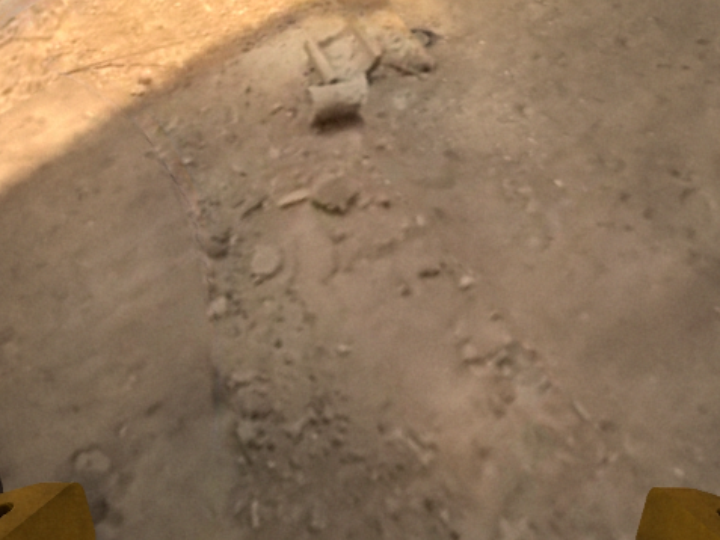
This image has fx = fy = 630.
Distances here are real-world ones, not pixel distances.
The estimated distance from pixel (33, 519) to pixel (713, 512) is 0.086m.
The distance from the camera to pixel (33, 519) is 0.079m.
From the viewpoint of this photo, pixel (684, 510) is 0.080m away.
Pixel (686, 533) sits 0.080m from the camera.
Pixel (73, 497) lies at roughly 0.088m from the camera.
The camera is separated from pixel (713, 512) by 0.079m.
